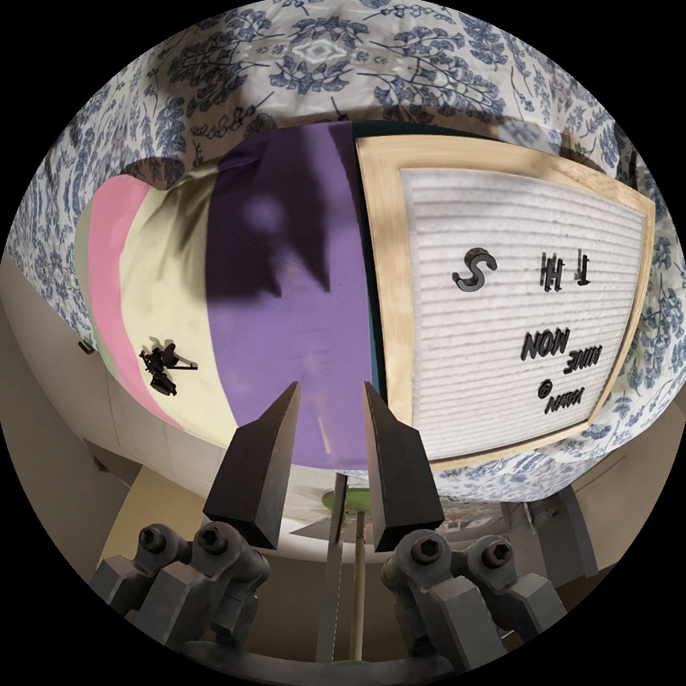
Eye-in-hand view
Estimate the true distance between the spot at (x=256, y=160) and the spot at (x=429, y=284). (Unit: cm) Close to 11.8 cm.
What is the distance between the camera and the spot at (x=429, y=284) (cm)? About 10.5 cm from the camera.
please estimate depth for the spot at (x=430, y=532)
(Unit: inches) About 1.3 in.
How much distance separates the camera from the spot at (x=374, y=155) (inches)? Around 2.9 in.
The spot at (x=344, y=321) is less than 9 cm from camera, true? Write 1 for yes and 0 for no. 0
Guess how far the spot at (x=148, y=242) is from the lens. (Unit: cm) I'd say 11.4 cm.
